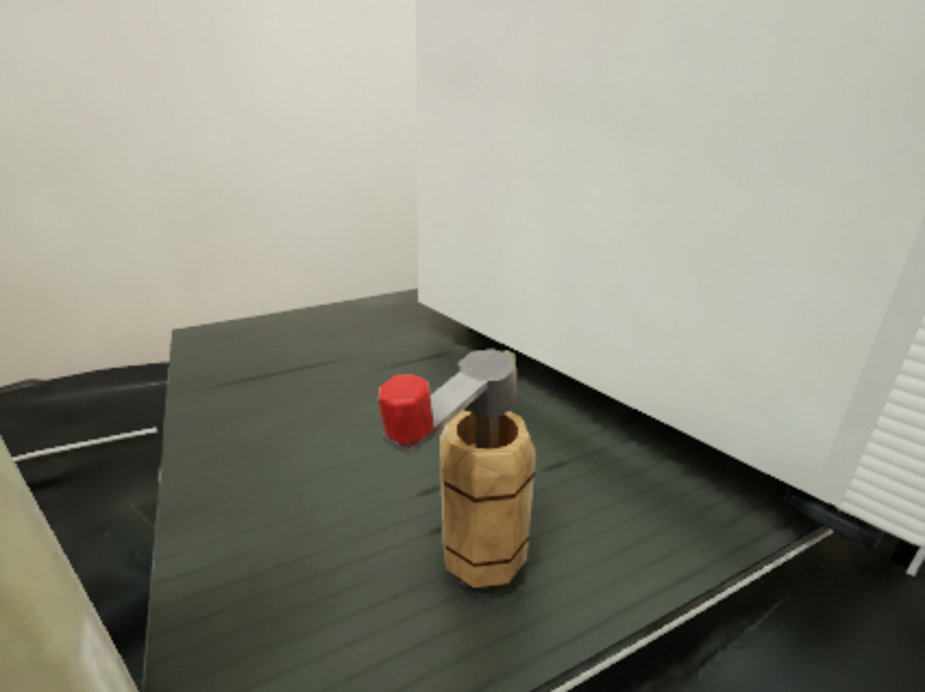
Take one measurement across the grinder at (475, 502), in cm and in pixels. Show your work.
Real size ~ 4.4 cm
Endpoints: (441, 502), (531, 502)
Apparent size = 531 - 441 = 90 px
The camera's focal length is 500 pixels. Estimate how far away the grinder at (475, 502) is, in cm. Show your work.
Distance from the camera = focal length * real size / apparent size = 500 * 4.4 / 90 = 24.4 cm
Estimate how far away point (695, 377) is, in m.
0.31
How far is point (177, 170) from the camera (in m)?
0.80
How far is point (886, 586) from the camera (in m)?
0.45
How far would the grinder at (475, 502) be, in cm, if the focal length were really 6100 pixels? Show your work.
Distance from the camera = focal length * real size / apparent size = 6100 * 4.4 / 90 = 298.2 cm
